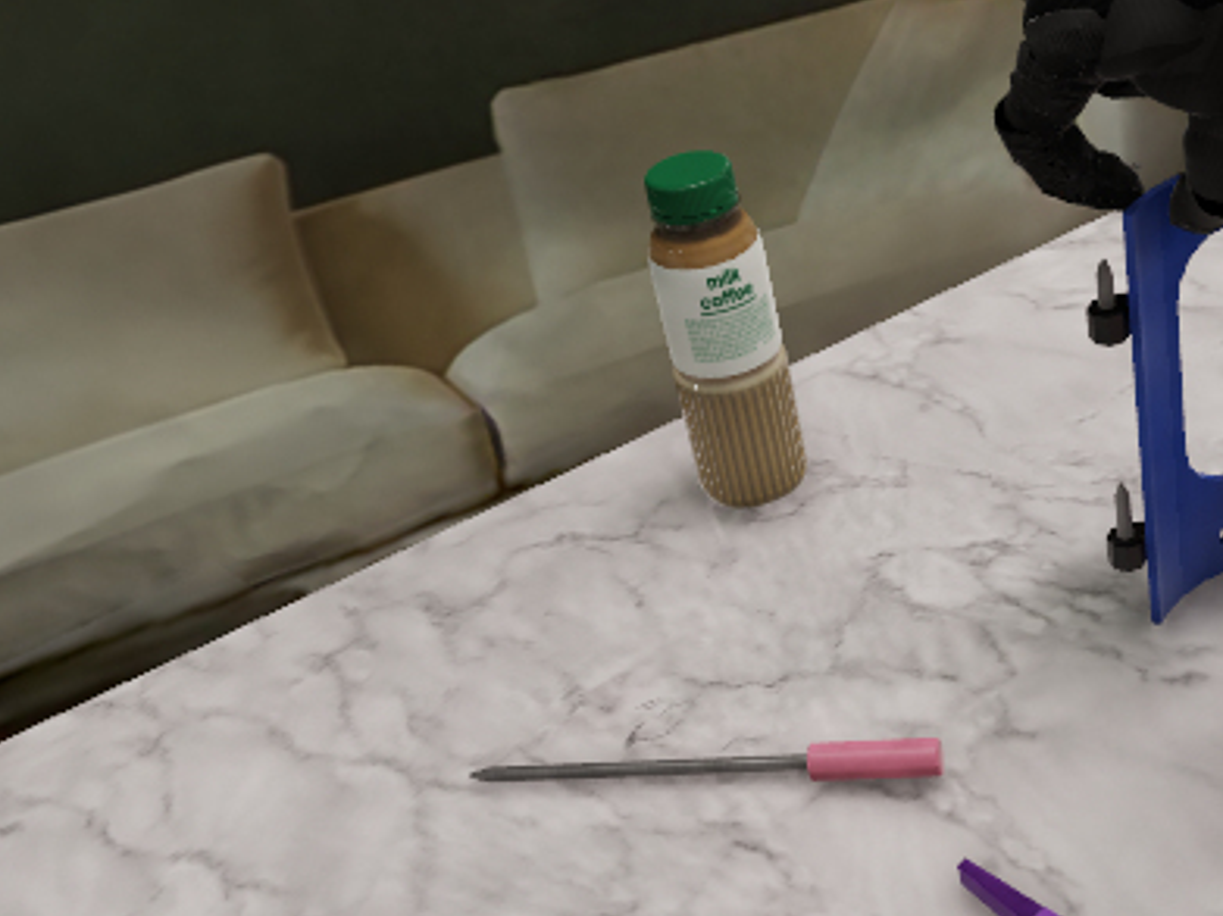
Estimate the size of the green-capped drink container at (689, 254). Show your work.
Real span ≈ 17.3 cm
Edge pixels: (683, 153), (761, 506)
Span in pixels = √((761 − 683)² + (506 − 153)²) = 362 px
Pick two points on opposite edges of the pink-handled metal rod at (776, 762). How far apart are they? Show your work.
Real span ≈ 19.0 cm
Edge pixels: (469, 774), (944, 756)
Span in pixels = √((944 − 469)² + (774 − 756)²) = 475 px
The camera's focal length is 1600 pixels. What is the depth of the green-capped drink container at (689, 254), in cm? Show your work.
Distance from the camera = focal length × real span / span in pixels = 1600 × 17.3 / 362 = 76.5 cm
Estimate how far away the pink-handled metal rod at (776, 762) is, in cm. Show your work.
Distance from the camera = focal length × real span / span in pixels = 1600 × 19.0 / 475 = 64.0 cm
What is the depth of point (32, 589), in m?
0.923
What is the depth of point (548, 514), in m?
0.790
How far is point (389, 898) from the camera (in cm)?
59.6
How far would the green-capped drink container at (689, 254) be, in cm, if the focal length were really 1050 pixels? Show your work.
Distance from the camera = focal length × real span / span in pixels = 1050 × 17.3 / 362 = 50.2 cm
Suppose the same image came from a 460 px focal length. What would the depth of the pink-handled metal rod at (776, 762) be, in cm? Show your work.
Distance from the camera = focal length × real span / span in pixels = 460 × 19.0 / 475 = 18.4 cm
